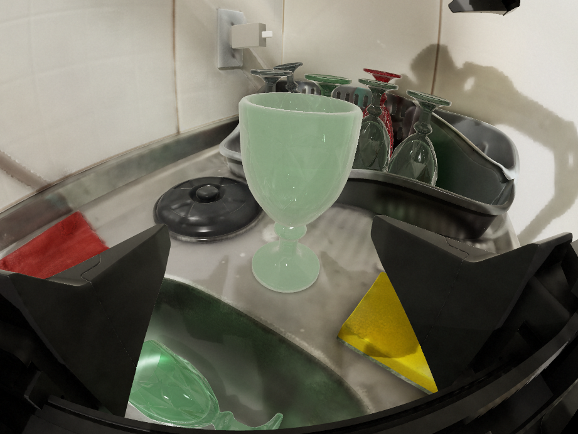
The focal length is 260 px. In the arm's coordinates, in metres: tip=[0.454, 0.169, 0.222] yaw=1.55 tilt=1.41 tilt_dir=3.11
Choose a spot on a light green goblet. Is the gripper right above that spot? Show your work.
Light green goblet: pixel (317, 162)
Where the gripper would land: (260, 396)
Gap right in the image ≈ 0.029 m
Gap up in the image ≈ 0.051 m
Image right, in the arm's axes = (cos(yaw), sin(yaw)) = (cos(1.55), sin(1.55)) = (0.021, 1.000)
Image up, in the arm's axes = (-sin(yaw), cos(yaw)) = (-1.000, 0.021)
Move = gap right × image right + gap up × image up = 0.029 × (0.021, 1.000) + 0.051 × (-1.000, 0.021) = (-0.050, 0.030) m
Target = tip + move = (0.454, 0.169) + (-0.050, 0.030) = (0.404, 0.199) m
Distance to move = √((-0.050)² + 0.030²) = 0.058 m
Lined up (within 0.02 m)? 0.058 ≥ 0.02, so no
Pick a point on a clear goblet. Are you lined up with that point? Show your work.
Clear goblet: pixel (415, 156)
Where the gripper would land: (260, 396)
Gap right in the image ≈ 0.206 m
Gap up in the image ≈ 0.189 m
Image right, in the arm's axes = (cos(yaw), sin(yaw)) = (cos(1.55), sin(1.55)) = (0.021, 1.000)
Image up, in the arm's axes = (-sin(yaw), cos(yaw)) = (-1.000, 0.021)
Move = gap right × image right + gap up × image up = 0.206 × (0.021, 1.000) + 0.189 × (-1.000, 0.021) = (-0.185, 0.210) m
Target = tip + move = (0.454, 0.169) + (-0.185, 0.210) = (0.269, 0.379) m
Distance to move = √((-0.185)² + 0.210²) = 0.280 m
Lined up (within 0.02 m)? 0.280 ≥ 0.02, so no
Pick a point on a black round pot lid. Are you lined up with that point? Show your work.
Black round pot lid: pixel (204, 214)
Where the gripper would land: (260, 396)
Gap right in the image ≈ -0.057 m
Gap up in the image ≈ 0.155 m
Image right, in the arm's axes = (cos(yaw), sin(yaw)) = (cos(1.55), sin(1.55)) = (0.021, 1.000)
Image up, in the arm's axes = (-sin(yaw), cos(yaw)) = (-1.000, 0.021)
Move = gap right × image right + gap up × image up = -0.057 × (0.021, 1.000) + 0.155 × (-1.000, 0.021) = (-0.156, -0.054) m
Target = tip + move = (0.454, 0.169) + (-0.156, -0.054) = (0.298, 0.115) m
Distance to move = √((-0.156)² + (-0.054)²) = 0.165 m
Lined up (within 0.02 m)? 0.165 ≥ 0.02, so no
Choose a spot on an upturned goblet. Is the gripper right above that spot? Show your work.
Upturned goblet: pixel (272, 77)
Where the gripper would land: (260, 396)
Gap right in the image ≈ 0.027 m
Gap up in the image ≈ 0.308 m
Image right, in the arm's axes = (cos(yaw), sin(yaw)) = (cos(1.55), sin(1.55)) = (0.021, 1.000)
Image up, in the arm's axes = (-sin(yaw), cos(yaw)) = (-1.000, 0.021)
Move = gap right × image right + gap up × image up = 0.027 × (0.021, 1.000) + 0.308 × (-1.000, 0.021) = (-0.307, 0.033) m
Target = tip + move = (0.454, 0.169) + (-0.307, 0.033) = (0.147, 0.202) m
Distance to move = √((-0.307)² + 0.033²) = 0.309 m
Lined up (within 0.02 m)? 0.309 ≥ 0.02, so no
